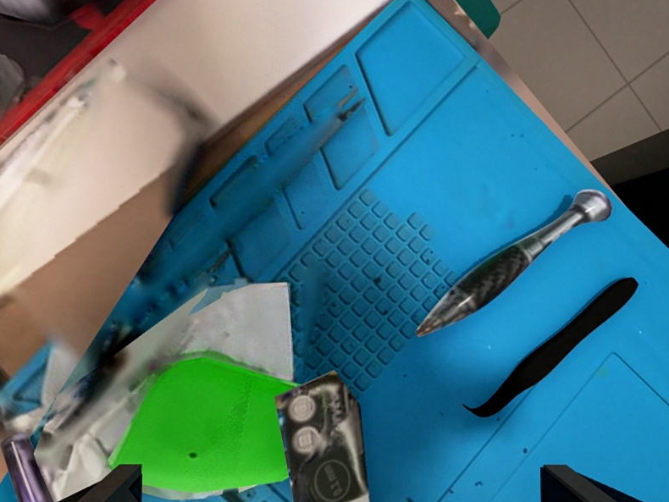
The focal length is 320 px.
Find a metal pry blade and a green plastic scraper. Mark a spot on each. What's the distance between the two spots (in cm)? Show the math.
Metal pry blade: pixel (309, 410), depth ≈ 13.7 cm
Green plastic scraper: pixel (175, 422), depth ≈ 13.2 cm
Gap across the image ≈ 5.5 cm
Depth gap = 13.7 - 13.2 = 0.5 cm
Total distance = √(gap across the image² + depth gap²) = √(5.5² + 0.5²) = 5.5 cm
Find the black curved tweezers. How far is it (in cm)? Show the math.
Location: (567, 339)
Edges: (474, 414), (637, 283)
Apparent size = √((637 - 474)² + (414 - 283)²) = 209 px
True size ≈ 10.2 cm
Distance = focal length × true size / apparent size = 320 × 10.2 / 209 = 15.6 cm
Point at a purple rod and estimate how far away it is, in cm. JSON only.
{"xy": [21, 458], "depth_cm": 12.8}
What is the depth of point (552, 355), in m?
0.150
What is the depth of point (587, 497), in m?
0.072
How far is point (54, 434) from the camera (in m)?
0.132
